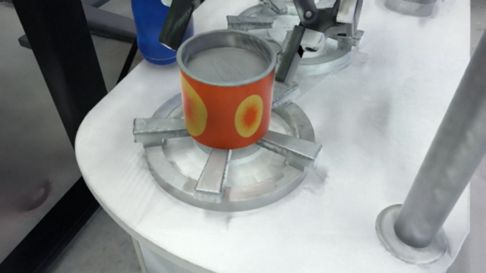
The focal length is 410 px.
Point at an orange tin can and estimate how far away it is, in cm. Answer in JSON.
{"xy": [208, 123], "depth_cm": 26.8}
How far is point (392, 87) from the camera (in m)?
0.379
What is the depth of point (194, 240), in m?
0.259
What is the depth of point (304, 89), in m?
0.374
